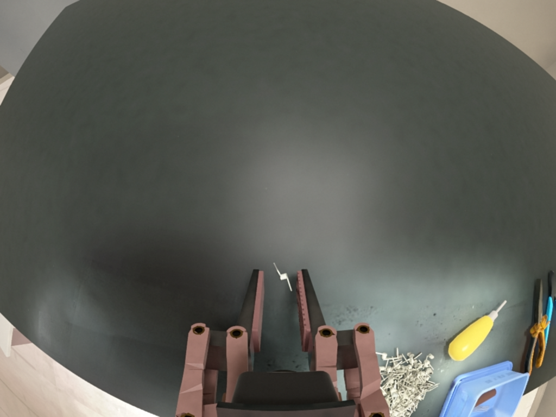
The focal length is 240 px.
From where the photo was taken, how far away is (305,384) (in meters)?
0.046

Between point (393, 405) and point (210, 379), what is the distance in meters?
0.176

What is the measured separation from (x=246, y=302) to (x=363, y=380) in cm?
7.7

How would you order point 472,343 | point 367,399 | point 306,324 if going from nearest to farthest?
point 367,399
point 306,324
point 472,343

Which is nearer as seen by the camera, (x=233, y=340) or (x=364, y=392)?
(x=364, y=392)

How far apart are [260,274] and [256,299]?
0.087ft

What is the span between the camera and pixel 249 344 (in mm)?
100

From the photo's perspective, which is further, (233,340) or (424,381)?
(424,381)

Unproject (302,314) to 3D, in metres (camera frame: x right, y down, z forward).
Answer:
(0.013, 0.058, 0.124)

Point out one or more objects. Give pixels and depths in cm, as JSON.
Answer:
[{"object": "orange pliers", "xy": [538, 291], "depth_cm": 17.2}]

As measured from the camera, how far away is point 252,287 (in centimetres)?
14.4

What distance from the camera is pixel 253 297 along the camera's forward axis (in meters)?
0.135

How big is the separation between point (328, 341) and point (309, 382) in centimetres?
5.5

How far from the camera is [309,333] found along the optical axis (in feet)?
0.364

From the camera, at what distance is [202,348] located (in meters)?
0.090

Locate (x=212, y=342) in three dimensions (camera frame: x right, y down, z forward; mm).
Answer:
(-31, 63, 99)

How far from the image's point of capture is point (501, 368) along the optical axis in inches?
6.27

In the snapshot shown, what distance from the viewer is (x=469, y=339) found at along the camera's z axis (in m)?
0.156
